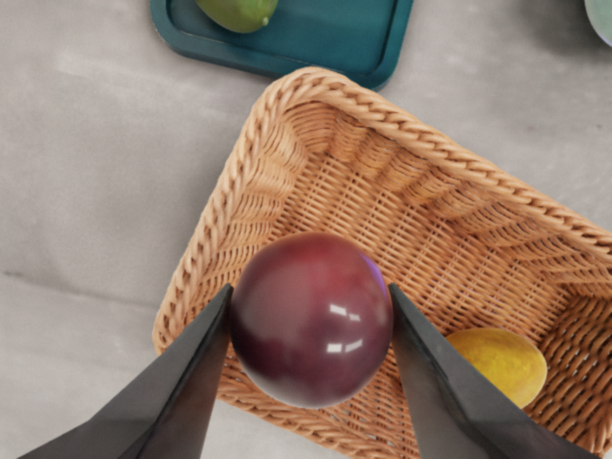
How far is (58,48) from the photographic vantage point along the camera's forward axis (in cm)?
20.2

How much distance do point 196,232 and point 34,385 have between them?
0.757 ft

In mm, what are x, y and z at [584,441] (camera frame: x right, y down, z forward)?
(183, 139, 197)

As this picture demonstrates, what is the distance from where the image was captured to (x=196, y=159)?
21.7cm

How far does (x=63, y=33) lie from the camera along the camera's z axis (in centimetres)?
20.0

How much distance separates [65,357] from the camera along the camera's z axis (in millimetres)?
247

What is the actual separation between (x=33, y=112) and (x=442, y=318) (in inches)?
13.12

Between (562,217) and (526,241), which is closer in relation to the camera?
(562,217)

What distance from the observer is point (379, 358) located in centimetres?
9.6

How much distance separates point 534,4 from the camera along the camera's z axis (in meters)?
0.199

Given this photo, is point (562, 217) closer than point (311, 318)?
No

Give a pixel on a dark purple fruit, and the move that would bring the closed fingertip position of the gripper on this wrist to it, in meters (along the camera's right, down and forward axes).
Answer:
[298, 288], offset (-0.004, -0.010, -0.035)

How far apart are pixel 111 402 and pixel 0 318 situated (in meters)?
0.255

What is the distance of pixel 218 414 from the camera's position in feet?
0.851

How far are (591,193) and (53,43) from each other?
0.396 meters

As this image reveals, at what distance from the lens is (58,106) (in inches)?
8.22

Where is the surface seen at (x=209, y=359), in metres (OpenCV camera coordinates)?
(-0.032, 0.043, 0.098)

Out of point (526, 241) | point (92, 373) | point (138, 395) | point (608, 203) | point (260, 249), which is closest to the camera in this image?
point (138, 395)
